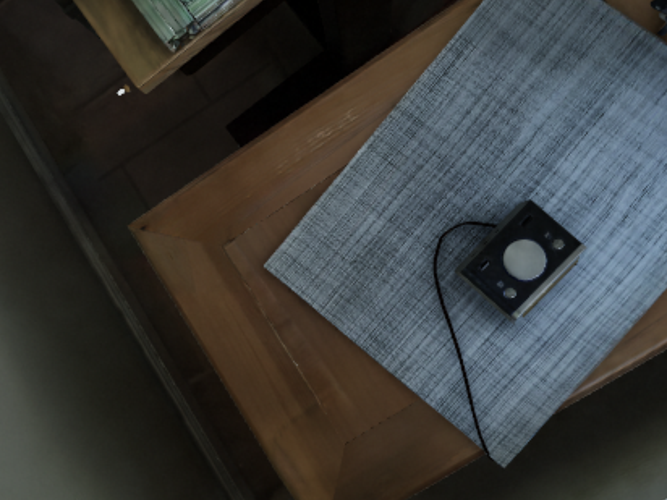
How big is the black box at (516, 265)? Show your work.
Physical span ≈ 10.1 cm
Edge pixels: (484, 298), (559, 223)
Apparent span = √((559 − 484)² + (298 − 223)²) = 106 px
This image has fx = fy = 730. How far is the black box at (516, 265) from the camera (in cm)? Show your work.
Distance from the camera = focal length × physical span ÷ apparent span = 730 × 10.1 ÷ 106 = 69.6 cm
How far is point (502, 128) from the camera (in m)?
0.779
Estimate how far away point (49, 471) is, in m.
0.893
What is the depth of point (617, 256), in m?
0.750
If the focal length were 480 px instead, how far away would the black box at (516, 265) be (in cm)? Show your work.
Distance from the camera = focal length × physical span ÷ apparent span = 480 × 10.1 ÷ 106 = 45.7 cm
